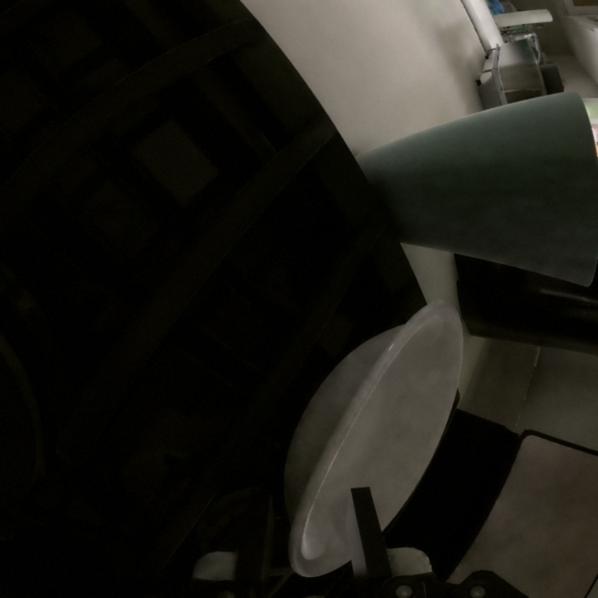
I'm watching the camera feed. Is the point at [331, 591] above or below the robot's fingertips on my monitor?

below

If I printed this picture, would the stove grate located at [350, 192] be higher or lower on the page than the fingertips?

higher

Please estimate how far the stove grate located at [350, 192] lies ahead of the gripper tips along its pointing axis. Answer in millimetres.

53

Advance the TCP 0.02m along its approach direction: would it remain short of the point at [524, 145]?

no

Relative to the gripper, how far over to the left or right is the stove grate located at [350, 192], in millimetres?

18 to the right

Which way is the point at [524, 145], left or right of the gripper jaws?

right

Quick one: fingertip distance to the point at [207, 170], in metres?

0.135

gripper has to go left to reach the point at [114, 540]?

yes

